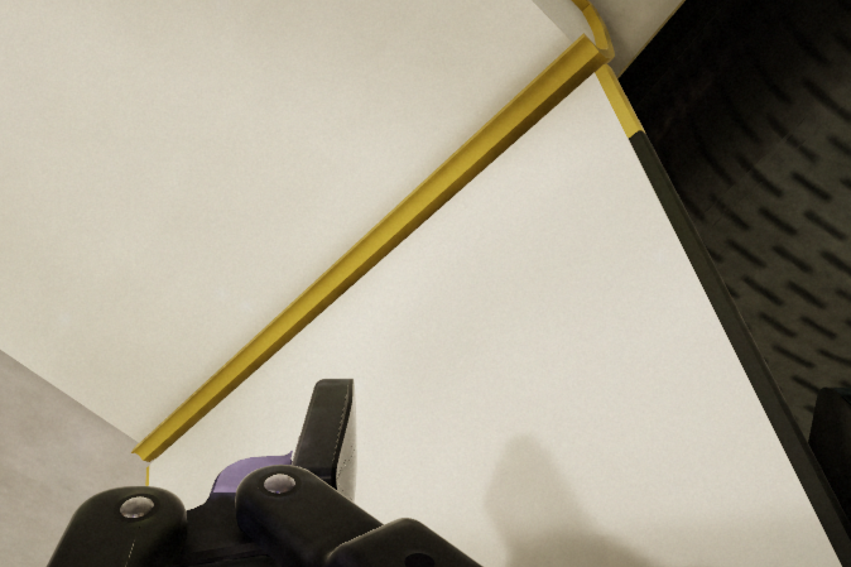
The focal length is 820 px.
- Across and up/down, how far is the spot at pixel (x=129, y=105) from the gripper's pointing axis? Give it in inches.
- 4.7 inches left; 1.9 inches up.
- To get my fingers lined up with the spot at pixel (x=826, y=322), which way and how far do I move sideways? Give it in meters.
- 0.141 meters right.
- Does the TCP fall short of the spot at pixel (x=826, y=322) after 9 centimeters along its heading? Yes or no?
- Yes.
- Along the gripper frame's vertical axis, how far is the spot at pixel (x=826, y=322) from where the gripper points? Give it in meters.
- 0.047 meters down.
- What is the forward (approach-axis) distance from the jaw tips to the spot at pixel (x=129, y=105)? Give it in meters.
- 0.102 meters.
